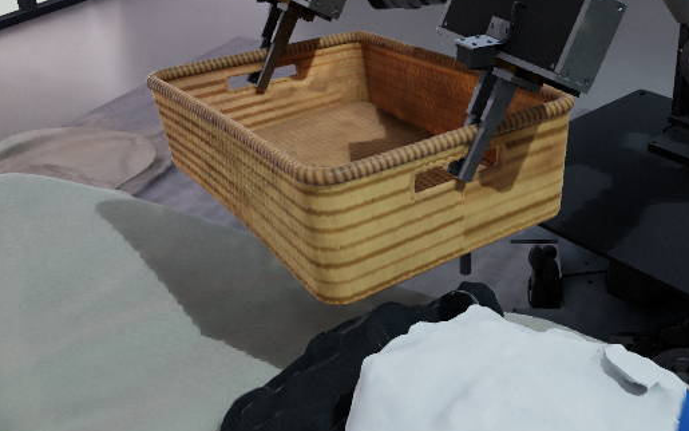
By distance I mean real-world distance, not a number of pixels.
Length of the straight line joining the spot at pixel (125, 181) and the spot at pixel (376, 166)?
165.4 centimeters.
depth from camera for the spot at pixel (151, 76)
102.6 centimeters.
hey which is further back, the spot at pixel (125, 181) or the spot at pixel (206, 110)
The spot at pixel (125, 181).
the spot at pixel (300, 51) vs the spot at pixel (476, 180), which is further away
The spot at pixel (300, 51).
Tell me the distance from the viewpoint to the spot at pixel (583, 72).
73.7 centimeters.
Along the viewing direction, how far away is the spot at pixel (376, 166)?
75.7 centimeters.
